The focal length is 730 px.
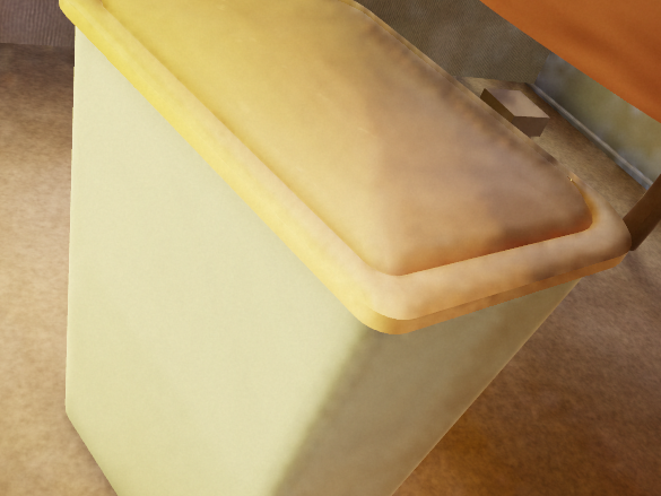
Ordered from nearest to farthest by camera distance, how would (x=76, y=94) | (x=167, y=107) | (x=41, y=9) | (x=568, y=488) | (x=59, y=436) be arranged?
(x=167, y=107), (x=76, y=94), (x=59, y=436), (x=568, y=488), (x=41, y=9)

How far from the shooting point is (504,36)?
2.895 ft

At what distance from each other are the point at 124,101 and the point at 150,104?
0.020 m

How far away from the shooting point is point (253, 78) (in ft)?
0.876

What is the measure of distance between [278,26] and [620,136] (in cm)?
83.4

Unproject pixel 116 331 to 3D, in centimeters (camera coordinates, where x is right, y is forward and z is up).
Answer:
(-10.0, 34.8, -3.9)

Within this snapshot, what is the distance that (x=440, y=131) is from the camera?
0.278 m

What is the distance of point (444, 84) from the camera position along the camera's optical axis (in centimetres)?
32.9

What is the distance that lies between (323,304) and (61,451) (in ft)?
0.862

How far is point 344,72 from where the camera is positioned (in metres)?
0.291

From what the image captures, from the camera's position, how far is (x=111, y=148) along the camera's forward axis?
30.2 cm

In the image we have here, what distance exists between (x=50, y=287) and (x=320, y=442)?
314mm

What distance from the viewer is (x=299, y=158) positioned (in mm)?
239

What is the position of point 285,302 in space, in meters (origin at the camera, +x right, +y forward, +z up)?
(-0.015, 0.239, -0.018)

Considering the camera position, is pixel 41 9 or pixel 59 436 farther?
pixel 41 9

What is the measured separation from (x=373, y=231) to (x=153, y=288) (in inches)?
4.93

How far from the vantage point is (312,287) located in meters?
0.226

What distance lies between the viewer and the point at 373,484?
1.147 ft

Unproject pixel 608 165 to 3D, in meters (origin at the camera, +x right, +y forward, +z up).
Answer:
(0.389, 1.002, 0.116)

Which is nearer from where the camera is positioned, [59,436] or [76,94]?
[76,94]

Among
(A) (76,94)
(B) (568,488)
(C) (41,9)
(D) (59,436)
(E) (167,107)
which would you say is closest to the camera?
(E) (167,107)

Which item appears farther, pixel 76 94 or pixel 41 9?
pixel 41 9
